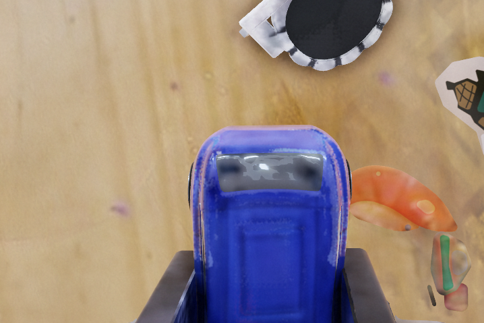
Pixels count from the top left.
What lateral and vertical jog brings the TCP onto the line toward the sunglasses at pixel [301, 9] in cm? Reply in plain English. Jog 0.8 cm right and 7.0 cm up.
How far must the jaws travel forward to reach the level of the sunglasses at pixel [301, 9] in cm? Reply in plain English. 7.9 cm from the fingertips.
